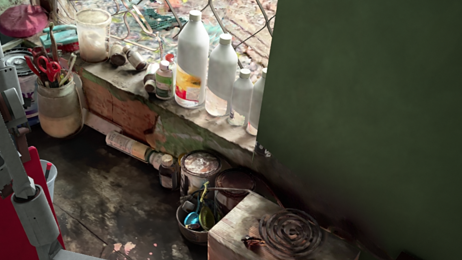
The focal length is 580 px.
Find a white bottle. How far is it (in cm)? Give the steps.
Pixel: (197, 68)
Edge pixels: (177, 61), (207, 63)
Span in pixels = √((207 - 177)² + (63 - 61)²) = 30 px
Actual span ≈ 8.4 cm
Depth = focal length · actual span / span in pixels = 580 · 8.4 / 30 = 162.4 cm
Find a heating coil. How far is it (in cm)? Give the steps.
Pixel: (311, 237)
Edge pixels: (259, 223), (320, 241)
Span in pixels = √((320 - 259)² + (241 - 223)²) = 64 px
Actual span ≈ 14.9 cm
Depth = focal length · actual span / span in pixels = 580 · 14.9 / 64 = 135.0 cm
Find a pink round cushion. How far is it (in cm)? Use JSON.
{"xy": [31, 18], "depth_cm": 192.9}
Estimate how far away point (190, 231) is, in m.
1.511
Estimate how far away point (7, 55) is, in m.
1.848
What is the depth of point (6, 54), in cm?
185.3
